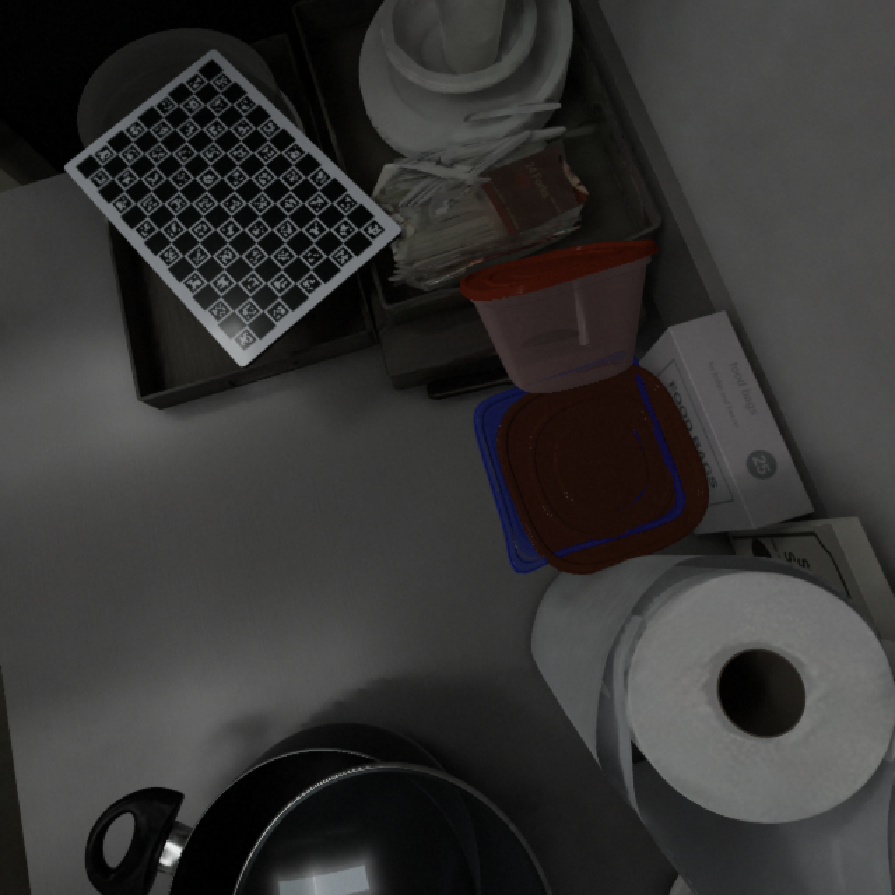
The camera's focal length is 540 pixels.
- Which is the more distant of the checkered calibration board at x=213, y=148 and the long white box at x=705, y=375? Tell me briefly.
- The checkered calibration board is farther.
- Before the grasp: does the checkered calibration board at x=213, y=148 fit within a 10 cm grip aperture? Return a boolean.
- False
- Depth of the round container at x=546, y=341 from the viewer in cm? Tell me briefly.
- Its depth is about 43.0 cm.
